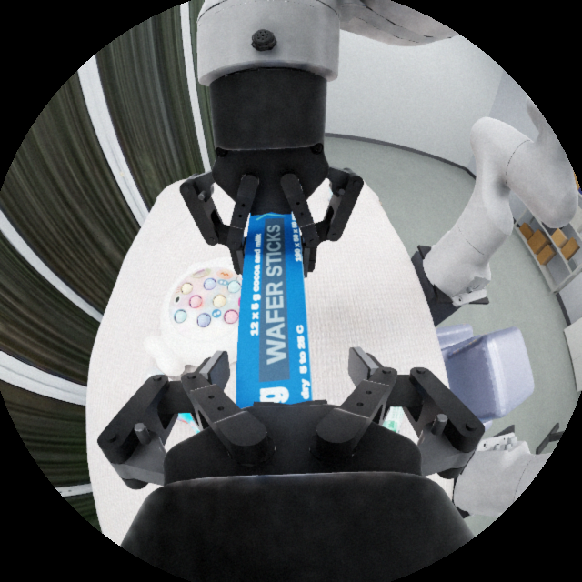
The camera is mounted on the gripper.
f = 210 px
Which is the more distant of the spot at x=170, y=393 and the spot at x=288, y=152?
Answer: spot at x=288, y=152
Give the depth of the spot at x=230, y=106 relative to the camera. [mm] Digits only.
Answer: 78
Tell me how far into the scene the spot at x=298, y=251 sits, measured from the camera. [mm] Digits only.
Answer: 179
